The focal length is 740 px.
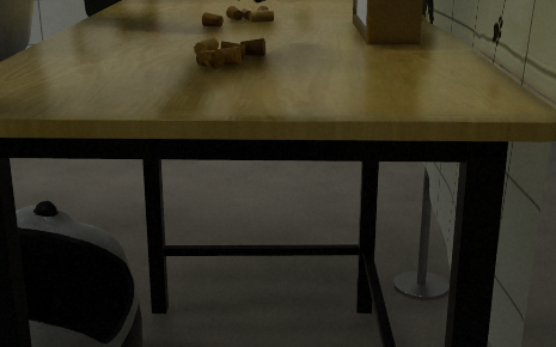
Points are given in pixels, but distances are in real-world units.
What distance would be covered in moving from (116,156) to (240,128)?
14.4 cm

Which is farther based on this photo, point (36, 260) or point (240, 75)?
point (36, 260)

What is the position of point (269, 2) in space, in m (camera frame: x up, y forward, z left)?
(0.354, 1.537, 0.017)

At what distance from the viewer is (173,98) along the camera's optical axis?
73.9cm

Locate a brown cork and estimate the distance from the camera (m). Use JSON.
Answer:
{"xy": [209, 56], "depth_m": 0.868}

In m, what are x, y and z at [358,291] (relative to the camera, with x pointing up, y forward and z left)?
(-0.281, 1.785, -0.190)

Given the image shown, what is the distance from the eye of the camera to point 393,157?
72.1cm

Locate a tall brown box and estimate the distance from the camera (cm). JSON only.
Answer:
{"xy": [380, 16], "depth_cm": 102.3}

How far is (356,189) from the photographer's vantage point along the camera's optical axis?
8.557ft

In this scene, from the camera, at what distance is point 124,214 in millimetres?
2382

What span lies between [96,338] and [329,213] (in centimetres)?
123.2

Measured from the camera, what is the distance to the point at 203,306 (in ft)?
5.992

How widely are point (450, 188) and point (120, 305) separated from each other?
2.103ft

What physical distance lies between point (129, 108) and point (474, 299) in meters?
0.392

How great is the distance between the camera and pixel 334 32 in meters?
1.144

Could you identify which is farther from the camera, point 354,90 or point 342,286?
point 342,286

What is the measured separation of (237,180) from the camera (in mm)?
2698

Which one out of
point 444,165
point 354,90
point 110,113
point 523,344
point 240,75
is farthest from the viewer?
point 523,344

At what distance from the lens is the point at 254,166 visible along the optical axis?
2.838 metres
